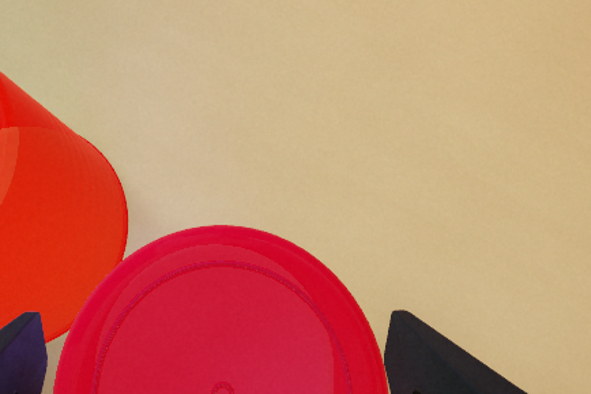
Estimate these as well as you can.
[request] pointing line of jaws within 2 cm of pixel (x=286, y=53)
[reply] No.
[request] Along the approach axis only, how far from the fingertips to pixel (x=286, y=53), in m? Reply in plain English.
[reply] In the gripper's forward direction, the gap from the tips to pixel (x=286, y=53) measures 0.114 m.
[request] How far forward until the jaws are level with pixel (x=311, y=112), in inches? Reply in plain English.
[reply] Measured along the approach axis, the fingertips are short of pixel (x=311, y=112) by 3.8 in.
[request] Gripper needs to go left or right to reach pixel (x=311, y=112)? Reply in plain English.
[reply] From the hand's current position, pixel (x=311, y=112) is to the right.
